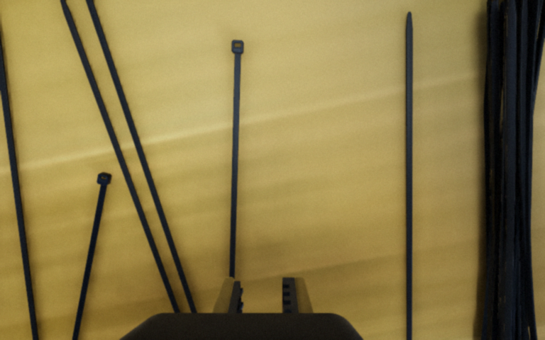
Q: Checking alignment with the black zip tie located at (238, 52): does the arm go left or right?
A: left
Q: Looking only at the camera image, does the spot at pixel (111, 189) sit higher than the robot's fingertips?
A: yes
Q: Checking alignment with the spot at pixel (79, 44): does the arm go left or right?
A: left
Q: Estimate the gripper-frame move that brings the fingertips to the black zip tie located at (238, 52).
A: 1.2 cm left / 9.0 cm up / 5.0 cm forward
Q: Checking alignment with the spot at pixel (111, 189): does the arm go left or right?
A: left
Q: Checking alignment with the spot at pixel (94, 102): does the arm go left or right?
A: left
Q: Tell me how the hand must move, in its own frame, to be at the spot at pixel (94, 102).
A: 8.0 cm left / 6.9 cm up / 5.5 cm forward
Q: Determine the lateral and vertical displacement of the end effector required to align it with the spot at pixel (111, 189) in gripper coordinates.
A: 7.7 cm left / 2.6 cm up
